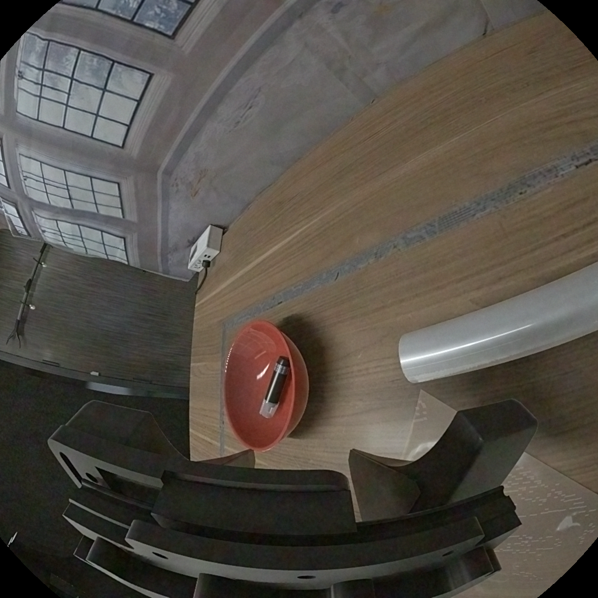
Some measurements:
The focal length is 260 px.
(1) How much distance separates the camera from the white power outlet box @ (213, 243) in cm? Tell me briefly.
Solution: About 62.9 centimetres from the camera.
(2) Guess how far the black marker @ (277, 386) is from the lens. Report lengths in cm. Tell me briefly.
Solution: Close to 31.5 centimetres.
(3) Straight-line distance, the white power outlet box @ (213, 243) to the black marker @ (277, 386) in cm? Tell me briefly.
Solution: Around 44.2 centimetres.
(4) If I'm looking through this camera, how far away is point (178, 134) in cm? Tell me briefly.
Solution: Roughly 35.8 centimetres from the viewpoint.
(5) Point (144, 116): more than 60 centimetres from the lens or not? (yes/no)
Solution: no
(6) Which has the lower depth value, point (111, 292) or point (86, 394)? Tell me briefly.
Solution: That's point (86, 394).
(7) Is point (240, 58) set back farther from the camera than point (319, 127)? (yes/no)
Solution: no
(8) Estimate the distance that separates point (319, 127) and point (26, 303). Report lengths in cm. Tell me briefly.
Solution: About 192.7 centimetres, straight-line.
